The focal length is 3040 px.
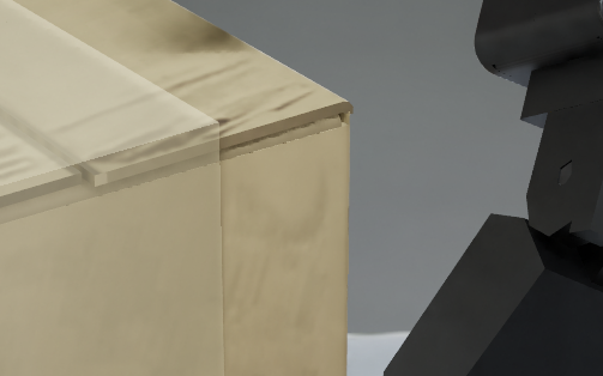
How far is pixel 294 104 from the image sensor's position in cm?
56.7

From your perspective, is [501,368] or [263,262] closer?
[501,368]

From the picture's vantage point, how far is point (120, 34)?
1.961 feet

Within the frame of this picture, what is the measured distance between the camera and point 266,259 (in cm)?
57.2

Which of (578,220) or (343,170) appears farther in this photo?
(343,170)

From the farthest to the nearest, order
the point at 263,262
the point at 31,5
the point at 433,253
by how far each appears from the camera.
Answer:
1. the point at 433,253
2. the point at 31,5
3. the point at 263,262

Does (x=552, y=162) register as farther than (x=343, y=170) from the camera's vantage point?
No

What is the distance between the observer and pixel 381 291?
2472 mm

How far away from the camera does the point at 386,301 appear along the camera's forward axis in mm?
2458

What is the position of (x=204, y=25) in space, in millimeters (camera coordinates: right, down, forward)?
(-19, -32, 601)

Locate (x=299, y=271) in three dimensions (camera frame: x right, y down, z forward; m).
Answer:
(0.000, 0.016, 0.578)

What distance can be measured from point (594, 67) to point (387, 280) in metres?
2.023

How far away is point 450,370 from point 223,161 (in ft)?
0.321

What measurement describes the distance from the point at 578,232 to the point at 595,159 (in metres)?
0.012

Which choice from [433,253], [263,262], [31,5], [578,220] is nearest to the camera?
[578,220]

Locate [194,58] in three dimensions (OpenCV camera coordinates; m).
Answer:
(-0.021, -0.025, 0.587)

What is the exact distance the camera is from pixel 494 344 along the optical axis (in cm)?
46.6

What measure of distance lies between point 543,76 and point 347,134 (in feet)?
0.313

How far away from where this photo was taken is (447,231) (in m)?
2.569

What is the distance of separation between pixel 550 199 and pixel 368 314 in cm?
197.5

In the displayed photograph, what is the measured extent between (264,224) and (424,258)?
1961 mm

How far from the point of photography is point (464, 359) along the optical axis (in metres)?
0.471

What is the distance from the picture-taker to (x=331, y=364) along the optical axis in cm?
59.1
